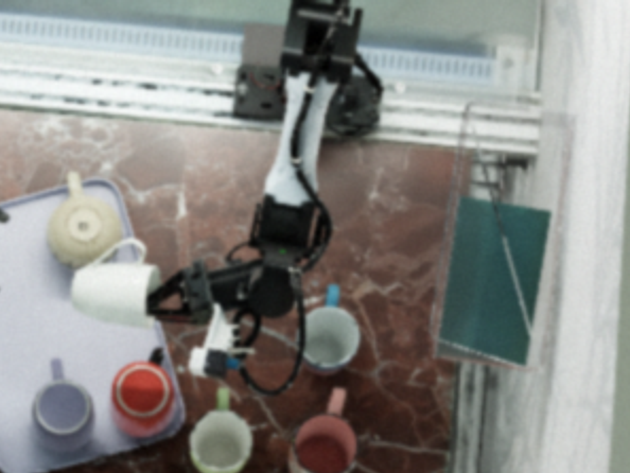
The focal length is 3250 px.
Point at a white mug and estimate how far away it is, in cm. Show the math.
Pixel: (102, 289)
Opposite edges: (74, 275), (159, 286)
Apparent span = √((159 - 74)² + (286 - 275)²) = 86 px
Physical span ≈ 11.6 cm
Distance = focal length · physical span / apparent span = 3250 · 11.6 / 86 = 438.4 cm
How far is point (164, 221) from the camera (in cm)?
446.0
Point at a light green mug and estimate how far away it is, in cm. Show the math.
Pixel: (230, 442)
Opposite edges: (201, 470), (239, 416)
Apparent span = √((239 - 201)² + (470 - 416)²) = 66 px
Physical span ≈ 9.0 cm
Distance = focal length · physical span / apparent span = 3250 · 9.0 / 66 = 443.2 cm
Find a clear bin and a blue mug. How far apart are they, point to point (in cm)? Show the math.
Clear bin: at (512, 145), depth ≈ 410.8 cm
Blue mug: at (319, 353), depth ≈ 440.9 cm
Difference across the image ≈ 32.5 cm
Depth difference = 440.9 - 410.8 = 30.1 cm
Distance = √(difference across the image² + depth difference²) = √(32.5² + 30.1²) = 44.3 cm
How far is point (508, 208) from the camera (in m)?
4.086
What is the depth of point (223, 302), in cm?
417.2
